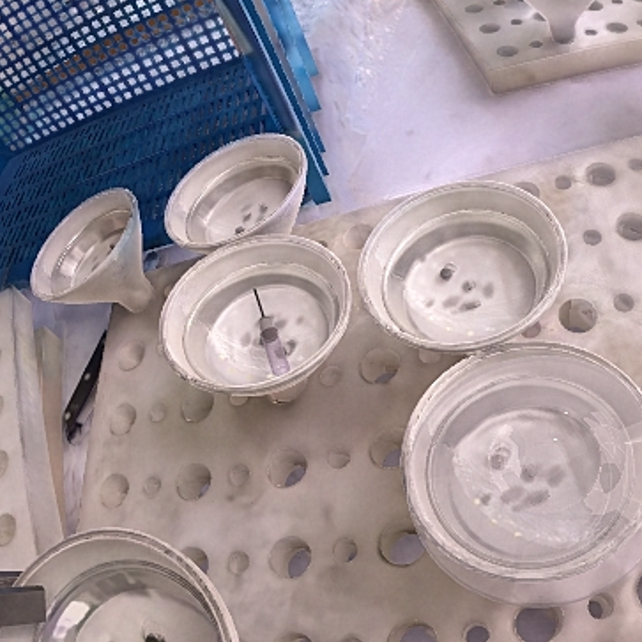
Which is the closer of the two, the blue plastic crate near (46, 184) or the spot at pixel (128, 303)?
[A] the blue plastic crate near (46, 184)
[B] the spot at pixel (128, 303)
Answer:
B
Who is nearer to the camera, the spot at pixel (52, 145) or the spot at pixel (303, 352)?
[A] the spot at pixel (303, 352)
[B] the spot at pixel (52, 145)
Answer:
A
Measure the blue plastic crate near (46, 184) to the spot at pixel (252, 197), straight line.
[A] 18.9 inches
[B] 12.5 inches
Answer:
A
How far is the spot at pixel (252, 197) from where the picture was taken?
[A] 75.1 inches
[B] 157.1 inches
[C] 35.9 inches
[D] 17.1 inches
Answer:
D
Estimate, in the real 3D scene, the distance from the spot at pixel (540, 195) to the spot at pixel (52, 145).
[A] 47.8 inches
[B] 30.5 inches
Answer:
B
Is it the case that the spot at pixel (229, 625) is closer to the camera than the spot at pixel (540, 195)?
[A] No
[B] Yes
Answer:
B
